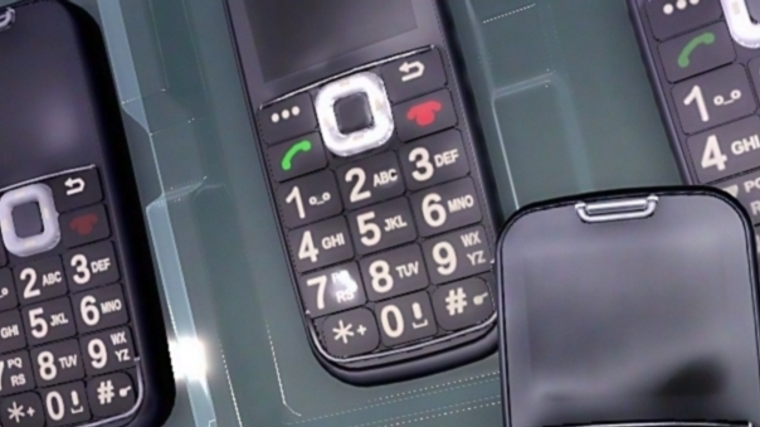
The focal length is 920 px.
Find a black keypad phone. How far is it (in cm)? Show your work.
Location: (350, 231)
Opposite edges: (348, 53), (428, 376)
Size in the image = √((428 − 348)² + (376 − 53)²) = 333 px
Real size ≈ 7.8 cm
Distance = focal length × real size / size in the image = 920 × 7.8 / 333 = 21.5 cm
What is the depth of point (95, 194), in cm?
23.6
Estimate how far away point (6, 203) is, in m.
0.243
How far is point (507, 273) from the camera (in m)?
0.192
